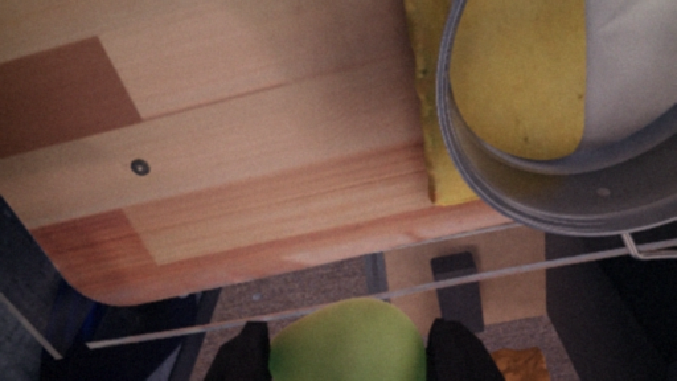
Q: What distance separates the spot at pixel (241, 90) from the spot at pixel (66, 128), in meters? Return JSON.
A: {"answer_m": 0.062}
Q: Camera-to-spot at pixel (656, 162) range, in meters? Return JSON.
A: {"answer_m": 0.145}
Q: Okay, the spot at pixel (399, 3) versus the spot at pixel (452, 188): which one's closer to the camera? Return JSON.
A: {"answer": "spot at pixel (399, 3)"}
